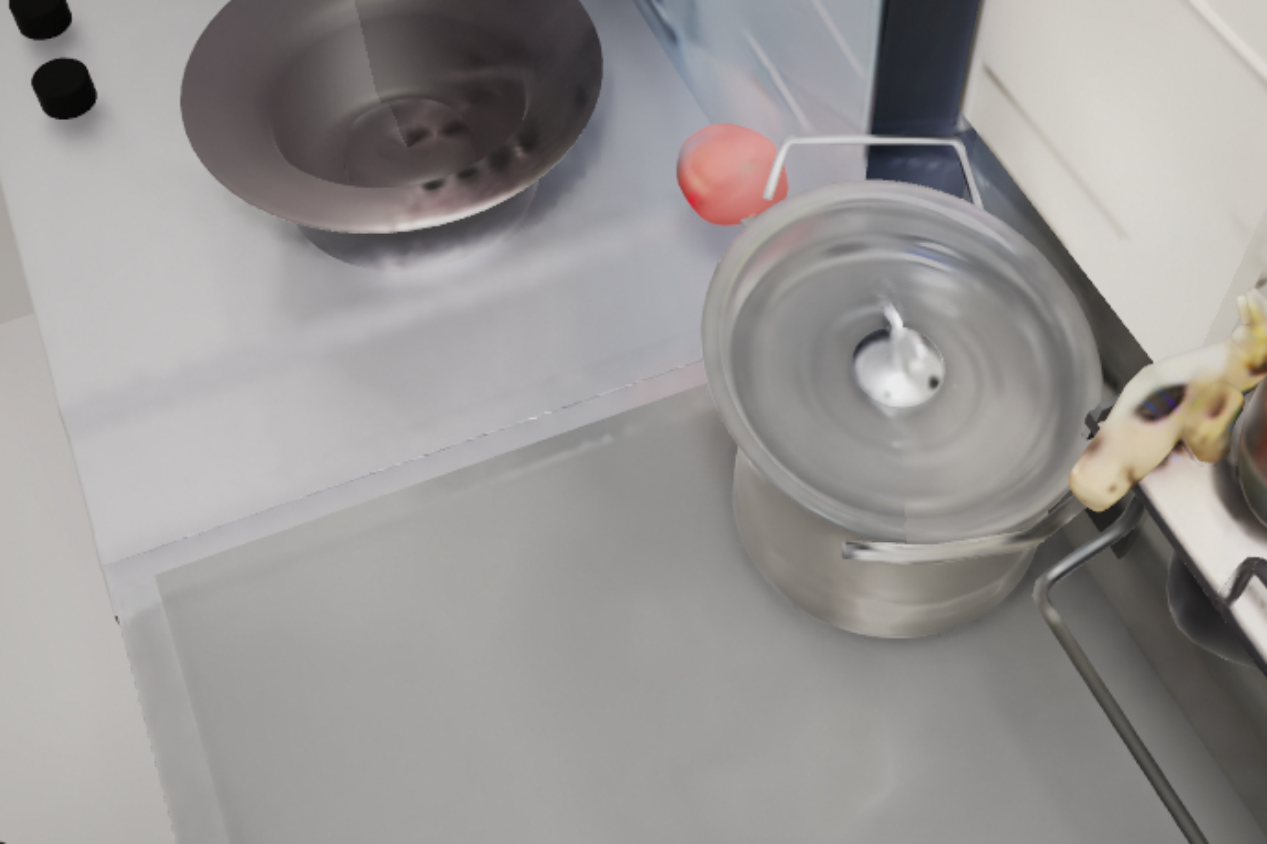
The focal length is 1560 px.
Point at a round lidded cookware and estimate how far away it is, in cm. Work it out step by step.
Location: (817, 350)
Opposite edges: (701, 349), (1097, 349)
Span in the image = 1097 − 701 = 396 px
Real span ≈ 20.9 cm
Depth = focal length × real span / span in the image = 1560 × 20.9 / 396 = 82.3 cm
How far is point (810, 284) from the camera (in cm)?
83.8
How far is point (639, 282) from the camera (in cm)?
102.3
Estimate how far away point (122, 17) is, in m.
1.176
